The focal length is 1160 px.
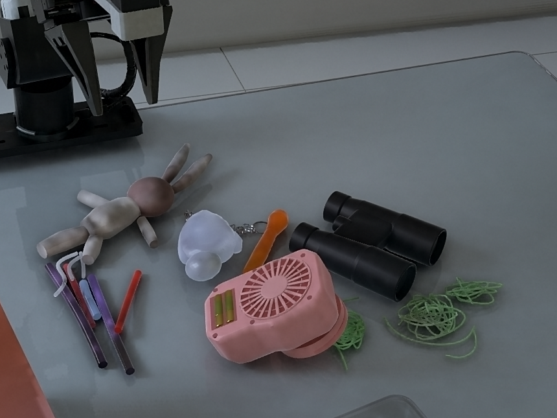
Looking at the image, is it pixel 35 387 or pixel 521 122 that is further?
pixel 521 122

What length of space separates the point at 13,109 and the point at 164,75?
0.962ft

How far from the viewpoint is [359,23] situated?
2.323 m

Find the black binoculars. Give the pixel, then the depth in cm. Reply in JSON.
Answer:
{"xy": [346, 256], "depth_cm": 108.6}

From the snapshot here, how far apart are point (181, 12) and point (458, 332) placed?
129.3 cm

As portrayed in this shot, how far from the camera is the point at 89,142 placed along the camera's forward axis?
1.247 meters

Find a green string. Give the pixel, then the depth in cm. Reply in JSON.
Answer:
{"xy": [354, 335], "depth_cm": 102.7}

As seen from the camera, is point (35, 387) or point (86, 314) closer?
point (35, 387)

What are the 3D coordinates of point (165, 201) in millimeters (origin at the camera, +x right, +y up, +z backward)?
(-112, 7, -1154)

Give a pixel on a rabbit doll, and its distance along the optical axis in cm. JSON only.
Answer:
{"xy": [155, 197], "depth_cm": 114.8}

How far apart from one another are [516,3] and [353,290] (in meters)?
1.467

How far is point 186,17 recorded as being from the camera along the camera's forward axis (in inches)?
86.92

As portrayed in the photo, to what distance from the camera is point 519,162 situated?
1276 millimetres

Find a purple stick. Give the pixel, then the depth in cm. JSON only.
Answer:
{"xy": [109, 326], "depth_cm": 103.1}

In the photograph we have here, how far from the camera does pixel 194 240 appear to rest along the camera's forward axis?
109.3 cm

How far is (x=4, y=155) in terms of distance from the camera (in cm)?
122.0

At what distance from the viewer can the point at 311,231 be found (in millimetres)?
1111

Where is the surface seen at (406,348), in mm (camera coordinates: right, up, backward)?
(114, -124, -1032)

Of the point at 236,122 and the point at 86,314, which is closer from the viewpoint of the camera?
the point at 86,314

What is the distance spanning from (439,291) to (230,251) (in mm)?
201

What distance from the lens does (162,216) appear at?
1.175 m

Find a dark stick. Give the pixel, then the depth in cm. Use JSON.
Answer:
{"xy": [81, 322], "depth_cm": 103.3}

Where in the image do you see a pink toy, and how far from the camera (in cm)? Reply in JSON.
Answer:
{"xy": [300, 282], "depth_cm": 97.6}
